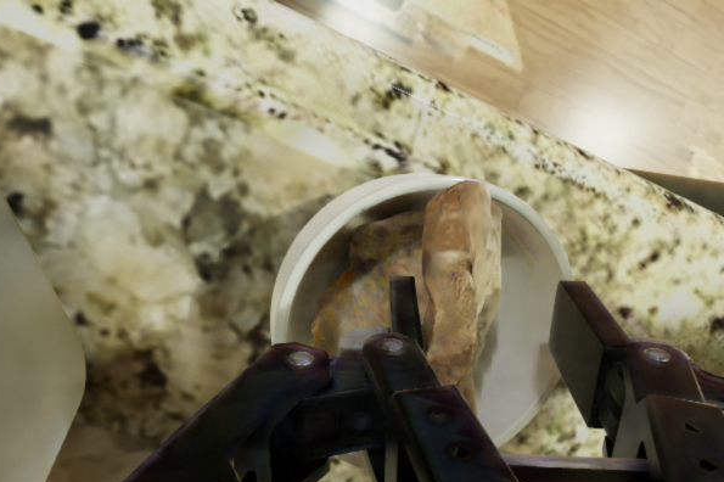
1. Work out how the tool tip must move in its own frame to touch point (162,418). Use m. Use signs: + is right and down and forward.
-0.118, 0.079, 0.049
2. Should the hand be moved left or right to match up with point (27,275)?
left
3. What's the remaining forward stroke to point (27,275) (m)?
0.019
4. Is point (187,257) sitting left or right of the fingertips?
left
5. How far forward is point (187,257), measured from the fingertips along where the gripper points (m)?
0.062
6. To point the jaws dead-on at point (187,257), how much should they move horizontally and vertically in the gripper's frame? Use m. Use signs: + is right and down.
-0.104, 0.011
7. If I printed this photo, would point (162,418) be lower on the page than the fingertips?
yes
